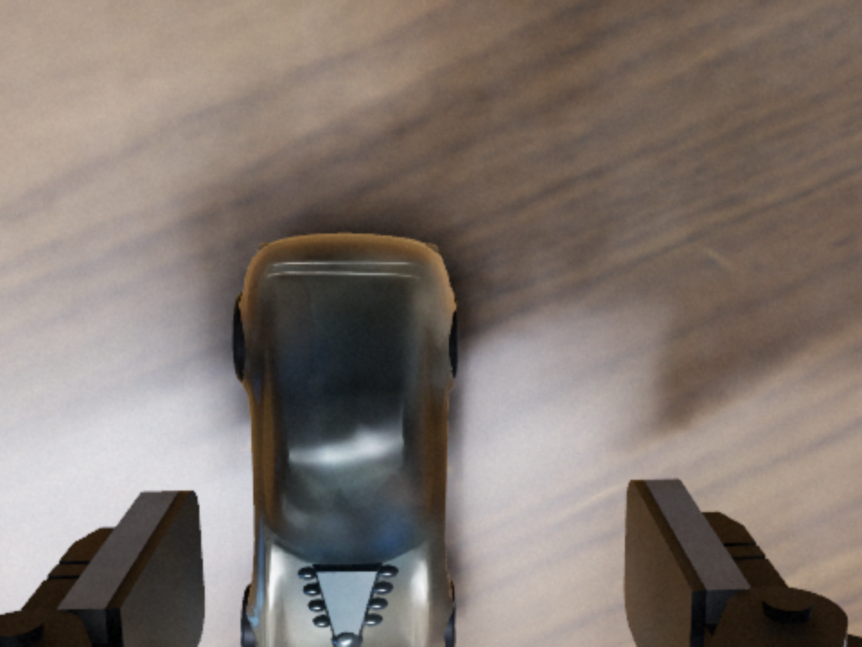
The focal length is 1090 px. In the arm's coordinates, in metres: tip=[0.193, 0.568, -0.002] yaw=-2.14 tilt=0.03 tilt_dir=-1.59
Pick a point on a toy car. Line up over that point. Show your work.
Toy car: pixel (336, 471)
Going straight down, the gripper lands at: (414, 505)
Error right in the picture ~ -0.012 m
Error up in the picture ~ 0.007 m
Picture right, in the arm's axes = (cos(yaw), sin(yaw)) = (cos(-2.14), sin(-2.14)) = (-0.539, -0.842)
Picture up, in the arm's axes = (-sin(yaw), cos(yaw)) = (0.842, -0.539)
Move = error right * picture right + error up * picture up = -0.012 * (-0.539, -0.842) + 0.007 * (0.842, -0.539) = (0.012, 0.006) m
Goal = tip + move = (0.193, 0.568) + (0.012, 0.006) = (0.205, 0.574) m
Length of the move = sqrt(0.012**2 + 0.006**2) = 0.013 m
Lined up already (within 0.02 m)? 0.013 < 0.02, so yes
